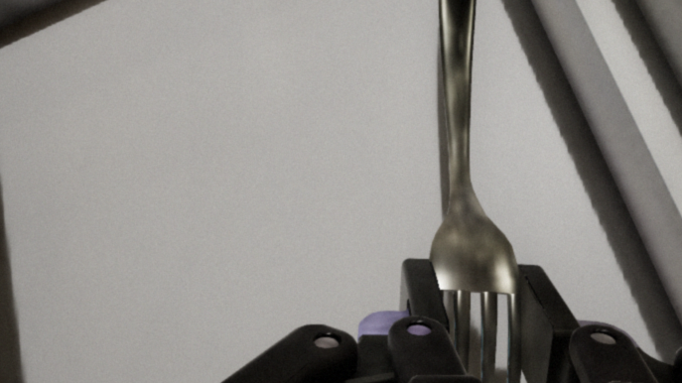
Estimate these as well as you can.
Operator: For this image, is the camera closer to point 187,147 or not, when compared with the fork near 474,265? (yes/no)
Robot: No
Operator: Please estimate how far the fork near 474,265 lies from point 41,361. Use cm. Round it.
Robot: 21
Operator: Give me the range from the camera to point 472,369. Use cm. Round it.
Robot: 23
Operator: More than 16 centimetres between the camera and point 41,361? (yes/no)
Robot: Yes
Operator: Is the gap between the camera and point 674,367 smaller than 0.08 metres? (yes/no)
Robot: No
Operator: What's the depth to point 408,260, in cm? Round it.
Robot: 16
